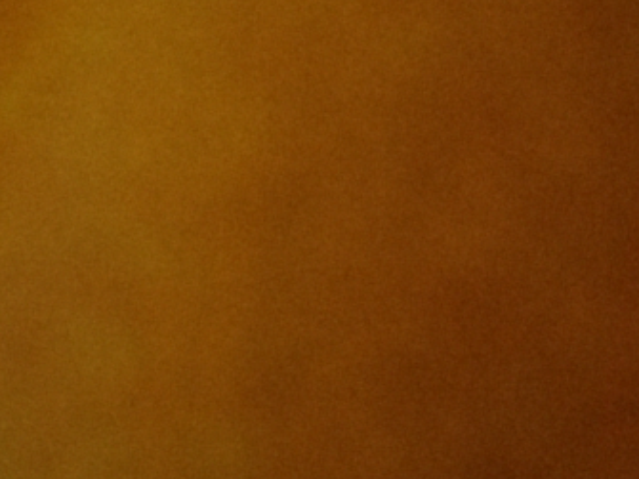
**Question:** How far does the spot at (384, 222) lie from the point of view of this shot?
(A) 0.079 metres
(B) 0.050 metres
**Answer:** B

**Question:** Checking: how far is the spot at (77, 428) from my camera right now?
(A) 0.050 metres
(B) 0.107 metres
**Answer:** A

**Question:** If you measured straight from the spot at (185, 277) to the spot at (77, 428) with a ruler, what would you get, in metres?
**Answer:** 0.008 metres

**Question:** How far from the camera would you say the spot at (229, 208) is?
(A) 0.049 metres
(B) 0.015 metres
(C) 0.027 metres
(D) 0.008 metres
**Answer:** A

